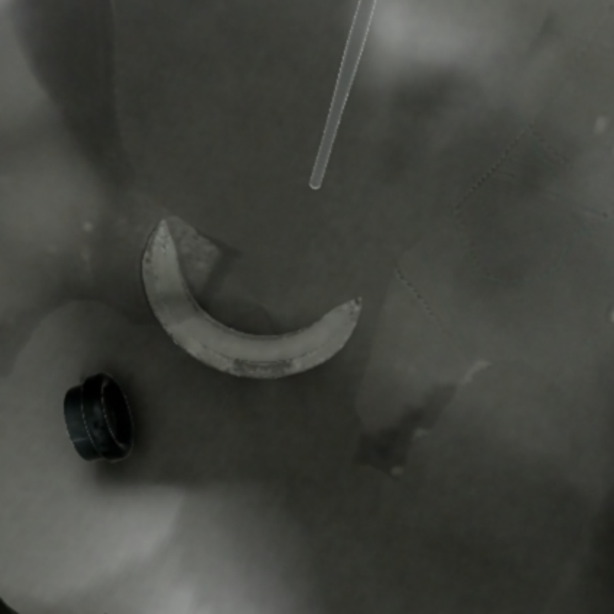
- Is the black drain plug at (99, 433) nearer than 40 centimeters to the camera or not? (yes/no)
- yes
- What's the range from the camera to point (606, 463) (cm)?
- about 19 centimeters
- what's the real distance point (424, 434) to point (446, 135)
Measure in cm.
- about 10 centimeters
- Estimate the distance between the camera and point (424, 434). Measure in cm.
- about 19 centimeters
- Between point (324, 378) and the black drain plug at (99, 433), how far is it (cm)?
- about 7 centimeters
